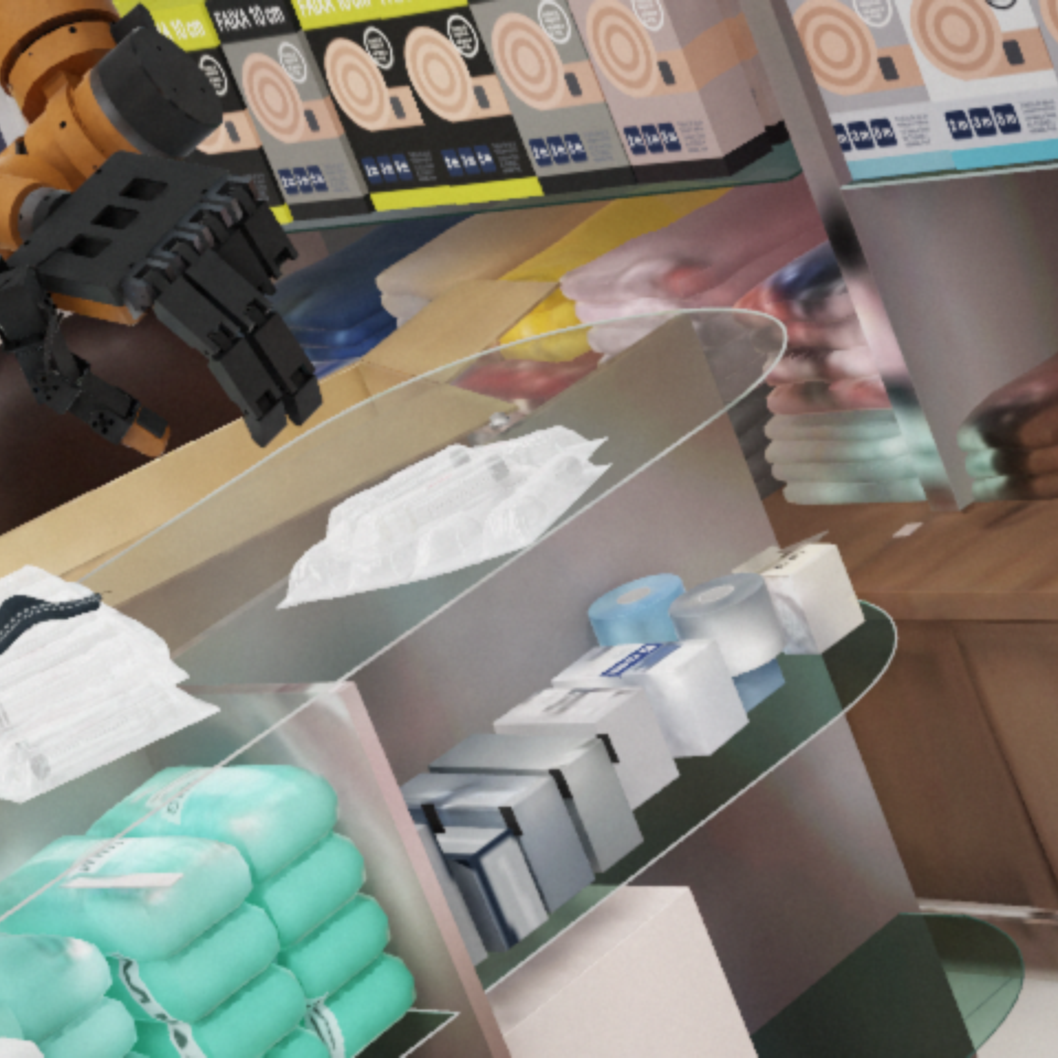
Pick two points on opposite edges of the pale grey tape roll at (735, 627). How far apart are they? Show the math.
True span ≈ 6.6 cm
Opposite edges: (692, 639), (775, 608)
Apparent span = √((775 - 692)² + (639 - 608)²) = 89 px
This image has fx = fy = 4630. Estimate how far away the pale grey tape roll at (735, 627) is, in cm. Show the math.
Distance from the camera = focal length × true span / apparent span = 4630 × 6.6 / 89 = 343.3 cm
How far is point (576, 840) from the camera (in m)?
3.170
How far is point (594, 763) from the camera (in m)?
3.184
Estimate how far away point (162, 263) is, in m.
3.064
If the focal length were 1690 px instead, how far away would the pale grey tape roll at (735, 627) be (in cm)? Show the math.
Distance from the camera = focal length × true span / apparent span = 1690 × 6.6 / 89 = 125.3 cm
